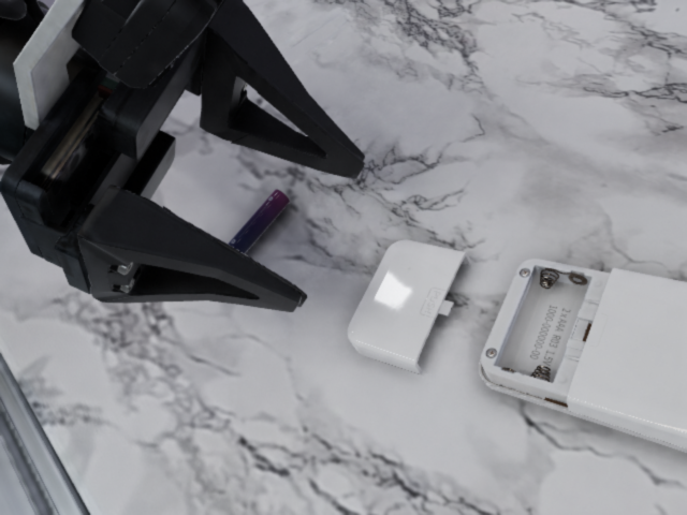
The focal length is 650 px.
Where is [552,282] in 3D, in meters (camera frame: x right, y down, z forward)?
(0.082, 0.010, 0.255)

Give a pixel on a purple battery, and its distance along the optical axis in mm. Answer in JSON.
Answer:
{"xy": [260, 219], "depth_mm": 335}

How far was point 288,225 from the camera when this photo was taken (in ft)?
1.109

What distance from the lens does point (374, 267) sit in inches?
11.84

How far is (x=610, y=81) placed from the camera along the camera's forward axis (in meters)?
0.306

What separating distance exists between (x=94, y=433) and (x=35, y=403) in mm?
51

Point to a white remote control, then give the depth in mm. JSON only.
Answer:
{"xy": [535, 353], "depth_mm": 241}

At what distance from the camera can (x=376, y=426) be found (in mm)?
257

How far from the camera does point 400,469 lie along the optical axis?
0.244m

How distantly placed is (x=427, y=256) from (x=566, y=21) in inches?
6.28

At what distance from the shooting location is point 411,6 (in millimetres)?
399

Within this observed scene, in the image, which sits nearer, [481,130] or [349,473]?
[349,473]

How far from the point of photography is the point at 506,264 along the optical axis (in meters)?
0.274

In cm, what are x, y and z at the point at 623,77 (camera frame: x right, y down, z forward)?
(13.2, -8.5, 30.4)

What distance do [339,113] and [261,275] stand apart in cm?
17.2

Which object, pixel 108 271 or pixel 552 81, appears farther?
pixel 552 81

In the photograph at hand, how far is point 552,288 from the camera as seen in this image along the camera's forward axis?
25.3 centimetres

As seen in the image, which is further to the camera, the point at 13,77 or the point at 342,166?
the point at 342,166

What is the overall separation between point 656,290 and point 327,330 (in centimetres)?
13.6
